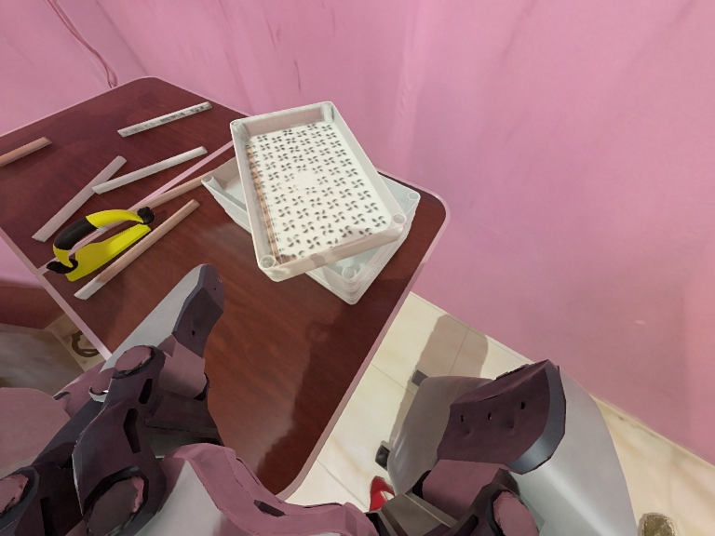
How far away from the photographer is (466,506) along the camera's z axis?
0.154ft

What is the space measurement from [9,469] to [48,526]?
48.4 cm

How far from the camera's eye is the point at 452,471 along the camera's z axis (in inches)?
2.46

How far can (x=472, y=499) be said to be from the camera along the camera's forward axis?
46mm

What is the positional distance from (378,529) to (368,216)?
0.907 feet

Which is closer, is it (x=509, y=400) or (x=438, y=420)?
(x=509, y=400)

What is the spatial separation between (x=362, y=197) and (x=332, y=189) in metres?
0.049

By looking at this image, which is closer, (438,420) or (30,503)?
(30,503)

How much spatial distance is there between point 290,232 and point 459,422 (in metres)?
0.264

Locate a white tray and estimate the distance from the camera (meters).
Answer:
[318,207], 0.303 meters

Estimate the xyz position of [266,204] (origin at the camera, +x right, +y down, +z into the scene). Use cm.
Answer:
(-13.4, -9.4, 30.8)

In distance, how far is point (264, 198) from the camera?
313 mm

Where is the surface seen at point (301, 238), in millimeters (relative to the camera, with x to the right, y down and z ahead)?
(-75, -39, 279)

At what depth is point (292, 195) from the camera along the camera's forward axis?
0.315 m

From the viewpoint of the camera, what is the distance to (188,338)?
0.261 feet

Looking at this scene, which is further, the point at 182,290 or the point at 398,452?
the point at 398,452

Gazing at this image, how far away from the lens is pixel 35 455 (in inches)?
11.46

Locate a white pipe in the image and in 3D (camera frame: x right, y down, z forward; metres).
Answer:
[54, 222], at (-0.604, -0.090, 0.417)

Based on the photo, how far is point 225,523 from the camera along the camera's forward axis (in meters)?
0.041
